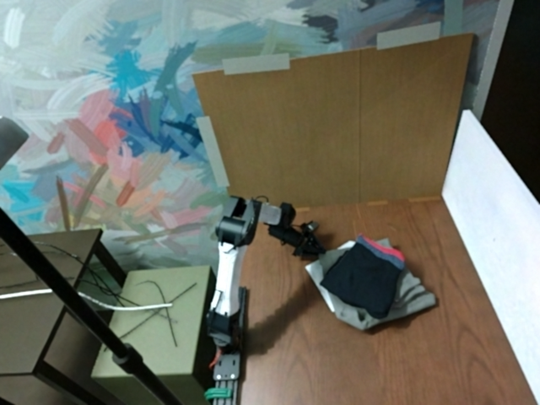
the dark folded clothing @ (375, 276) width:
20 centimeters.
